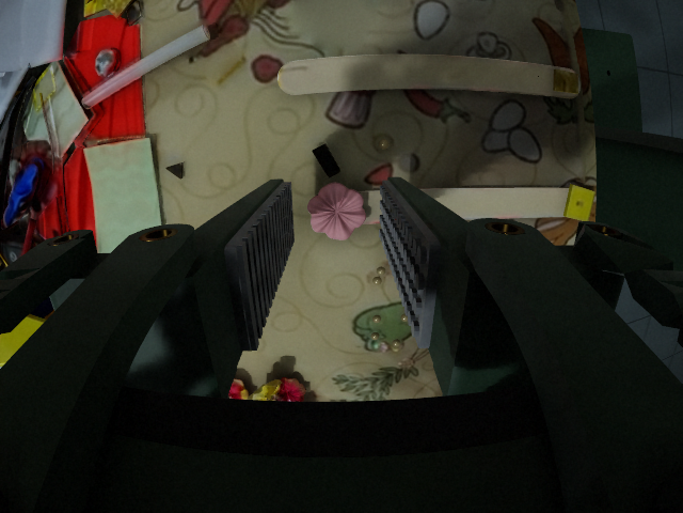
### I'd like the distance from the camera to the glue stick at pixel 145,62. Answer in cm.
11.8 centimetres

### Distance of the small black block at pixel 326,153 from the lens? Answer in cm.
14.0 centimetres

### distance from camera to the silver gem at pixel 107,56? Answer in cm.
11.6 centimetres

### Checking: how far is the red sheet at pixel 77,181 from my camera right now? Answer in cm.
13.7 centimetres

